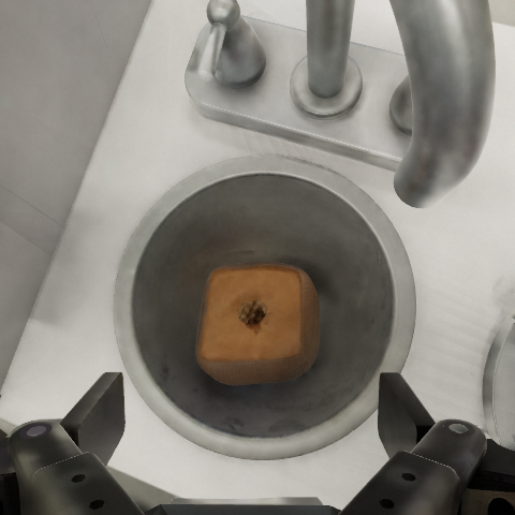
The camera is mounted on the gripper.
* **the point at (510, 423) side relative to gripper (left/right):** Right
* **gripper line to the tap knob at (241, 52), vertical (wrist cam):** Up 14 cm
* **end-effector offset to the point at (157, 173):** Left 6 cm, then up 8 cm, then forward 12 cm
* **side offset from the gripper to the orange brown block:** Left 1 cm
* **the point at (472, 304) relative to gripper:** Right 11 cm, then up 1 cm, then forward 8 cm
